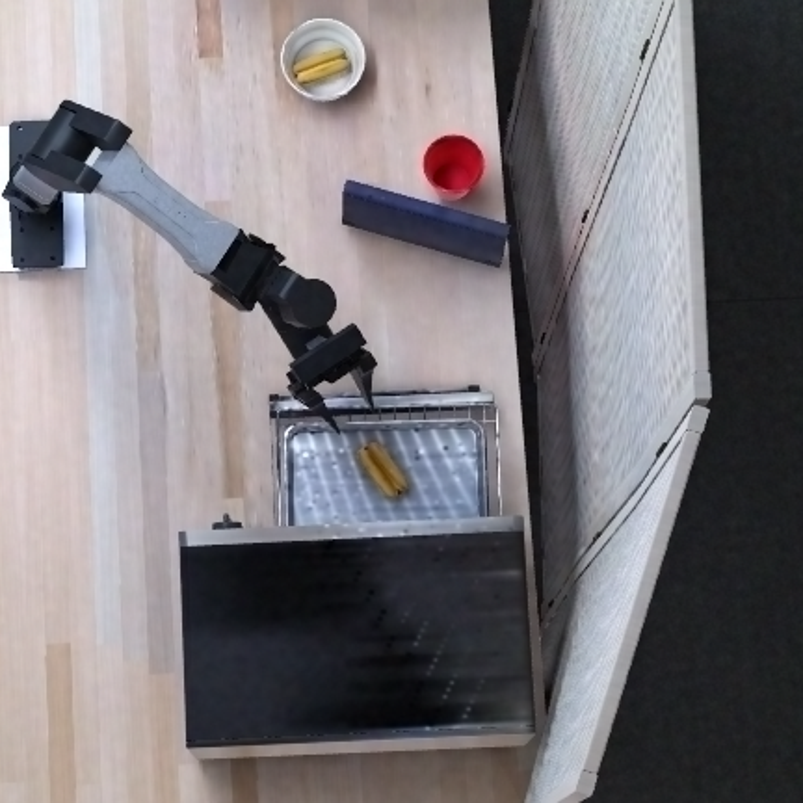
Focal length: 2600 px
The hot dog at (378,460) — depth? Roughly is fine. 11 ft.
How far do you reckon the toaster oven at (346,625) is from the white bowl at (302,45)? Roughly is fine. 3 ft.
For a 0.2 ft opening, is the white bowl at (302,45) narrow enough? No.
